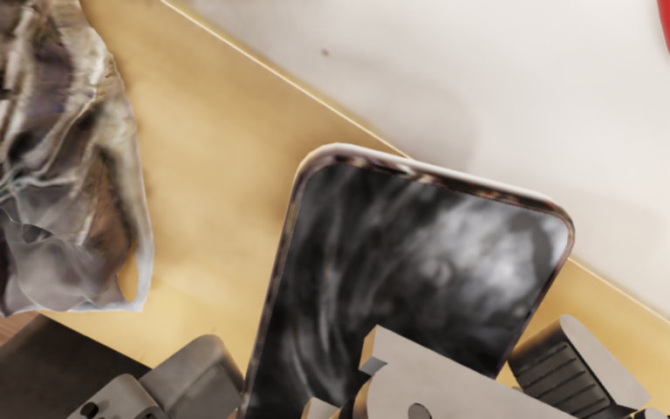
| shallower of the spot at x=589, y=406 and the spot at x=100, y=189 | the spot at x=589, y=406 |
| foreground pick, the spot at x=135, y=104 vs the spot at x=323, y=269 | the spot at x=323, y=269 |
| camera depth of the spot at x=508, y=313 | 0.12 m |
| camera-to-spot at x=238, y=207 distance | 0.15 m |
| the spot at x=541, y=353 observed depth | 0.12 m |
